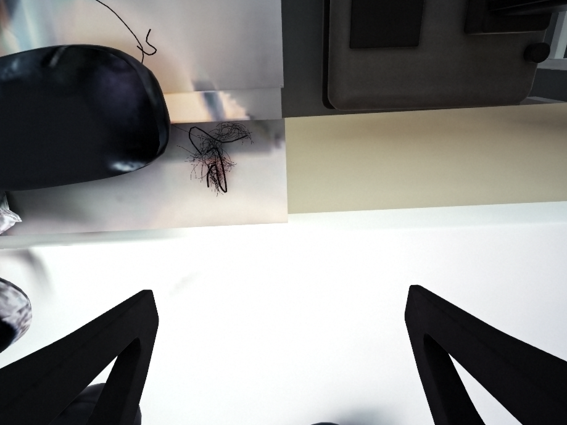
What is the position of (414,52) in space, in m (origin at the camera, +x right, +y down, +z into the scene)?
(0.288, -0.352, 0.760)

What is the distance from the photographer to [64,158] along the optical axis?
212mm

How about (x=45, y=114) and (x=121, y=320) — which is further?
(x=45, y=114)

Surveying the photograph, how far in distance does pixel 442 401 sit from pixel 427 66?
0.826 metres

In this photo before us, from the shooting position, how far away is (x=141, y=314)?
0.102 meters

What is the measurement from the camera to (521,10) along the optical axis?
1.916 feet

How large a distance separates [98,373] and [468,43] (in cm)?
90.3

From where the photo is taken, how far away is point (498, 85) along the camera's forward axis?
791 mm

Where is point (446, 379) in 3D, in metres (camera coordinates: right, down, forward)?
(0.044, 0.044, 0.095)

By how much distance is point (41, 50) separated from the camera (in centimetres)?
18.7

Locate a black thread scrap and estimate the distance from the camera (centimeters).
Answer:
(218,155), 24.1 centimeters

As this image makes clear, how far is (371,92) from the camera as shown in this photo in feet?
2.605

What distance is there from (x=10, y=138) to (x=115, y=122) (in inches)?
2.61

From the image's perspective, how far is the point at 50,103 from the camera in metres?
0.196

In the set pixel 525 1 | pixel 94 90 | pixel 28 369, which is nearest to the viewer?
pixel 28 369

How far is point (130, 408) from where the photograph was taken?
0.095 meters

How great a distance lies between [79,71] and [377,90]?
71.6cm

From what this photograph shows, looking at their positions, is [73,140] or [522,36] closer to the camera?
[73,140]

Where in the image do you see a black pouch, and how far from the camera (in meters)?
[6, 105], 0.198 meters
